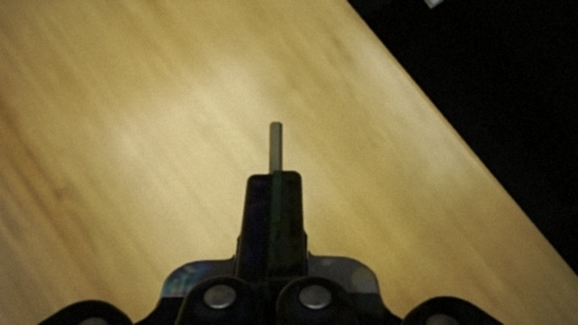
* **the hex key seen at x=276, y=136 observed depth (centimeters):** 14.2
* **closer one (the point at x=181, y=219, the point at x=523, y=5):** point at x=181, y=219
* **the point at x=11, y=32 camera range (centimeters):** 21.1
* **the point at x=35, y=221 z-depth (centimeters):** 19.9
